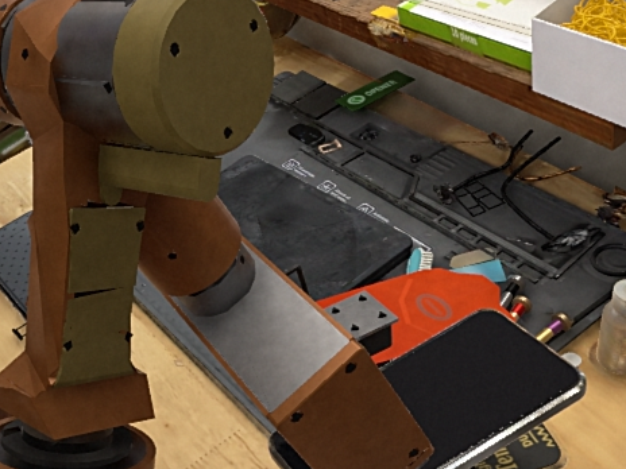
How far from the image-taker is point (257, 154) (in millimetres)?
864

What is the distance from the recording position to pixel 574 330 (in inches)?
25.25

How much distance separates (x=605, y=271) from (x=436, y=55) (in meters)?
0.200

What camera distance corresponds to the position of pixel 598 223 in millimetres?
719

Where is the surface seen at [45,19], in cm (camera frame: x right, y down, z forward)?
(-7.8, -6.3, 25.2)

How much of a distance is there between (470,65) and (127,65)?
484 millimetres

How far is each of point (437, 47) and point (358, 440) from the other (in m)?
0.417

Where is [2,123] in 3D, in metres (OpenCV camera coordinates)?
(-0.567, -0.203, 1.574)

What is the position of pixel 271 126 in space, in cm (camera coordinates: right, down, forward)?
(-4.2, -10.9, 89.7)

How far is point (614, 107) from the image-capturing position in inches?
23.06

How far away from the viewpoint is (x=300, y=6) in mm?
822

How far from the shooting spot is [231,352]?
0.357 metres

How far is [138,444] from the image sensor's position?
30.4 cm

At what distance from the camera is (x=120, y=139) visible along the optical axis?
0.831 feet

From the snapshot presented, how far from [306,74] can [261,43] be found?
710 millimetres

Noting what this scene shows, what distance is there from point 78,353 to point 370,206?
0.522 m

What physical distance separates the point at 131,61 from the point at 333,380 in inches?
6.03

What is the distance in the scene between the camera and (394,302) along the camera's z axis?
67.0 cm
